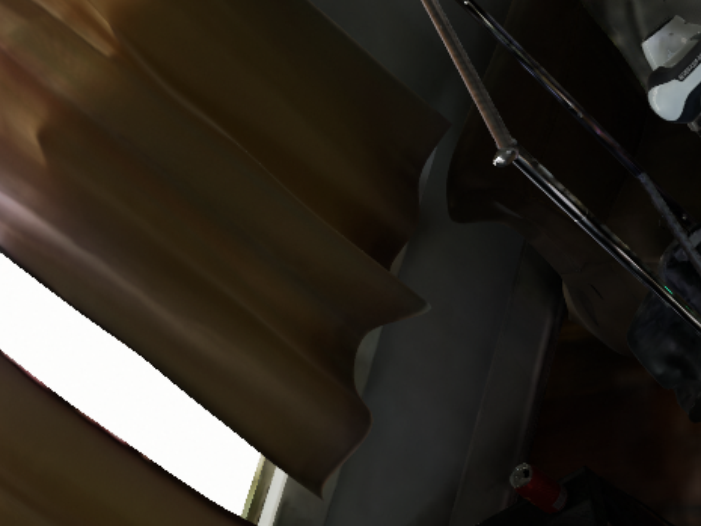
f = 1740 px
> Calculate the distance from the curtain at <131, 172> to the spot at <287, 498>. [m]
0.81 m.
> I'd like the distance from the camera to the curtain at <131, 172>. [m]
3.45 m.
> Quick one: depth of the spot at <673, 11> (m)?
3.96 m.
